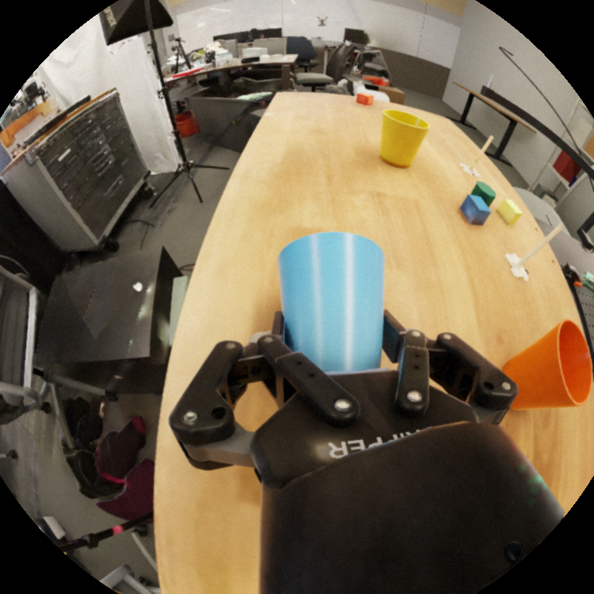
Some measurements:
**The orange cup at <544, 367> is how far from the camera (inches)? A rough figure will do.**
4

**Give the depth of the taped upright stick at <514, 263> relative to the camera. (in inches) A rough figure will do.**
9

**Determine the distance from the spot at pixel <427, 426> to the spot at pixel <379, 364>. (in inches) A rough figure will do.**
3

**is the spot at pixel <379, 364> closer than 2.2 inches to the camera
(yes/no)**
no

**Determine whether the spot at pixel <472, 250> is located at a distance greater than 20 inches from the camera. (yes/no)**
no

